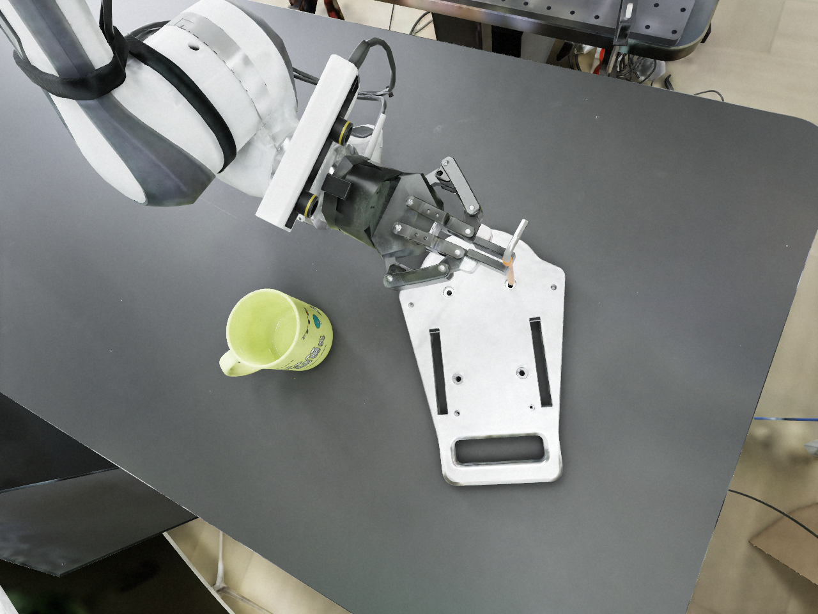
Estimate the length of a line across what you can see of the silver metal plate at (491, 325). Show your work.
True span ~ 15.4 cm
Opposite edges: (424, 388), (561, 354)
Apparent span = sqrt((561 - 424)**2 + (388 - 354)**2) = 141 px
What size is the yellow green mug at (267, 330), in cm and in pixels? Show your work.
True span ~ 12.1 cm
Opposite edges: (226, 334), (331, 325)
Apparent span = sqrt((331 - 226)**2 + (334 - 325)**2) = 105 px
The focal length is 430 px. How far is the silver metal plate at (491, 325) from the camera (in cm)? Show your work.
Depth = focal length * true span / apparent span = 430 * 15.4 / 141 = 47.0 cm
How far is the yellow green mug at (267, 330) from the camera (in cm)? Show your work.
Depth = focal length * true span / apparent span = 430 * 12.1 / 105 = 49.6 cm
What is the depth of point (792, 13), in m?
1.233
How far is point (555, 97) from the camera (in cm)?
53.6
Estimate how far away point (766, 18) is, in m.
1.246
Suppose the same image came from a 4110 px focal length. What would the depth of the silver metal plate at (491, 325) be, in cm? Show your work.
Depth = focal length * true span / apparent span = 4110 * 15.4 / 141 = 448.9 cm
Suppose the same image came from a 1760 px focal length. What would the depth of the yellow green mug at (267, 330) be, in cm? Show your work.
Depth = focal length * true span / apparent span = 1760 * 12.1 / 105 = 202.8 cm
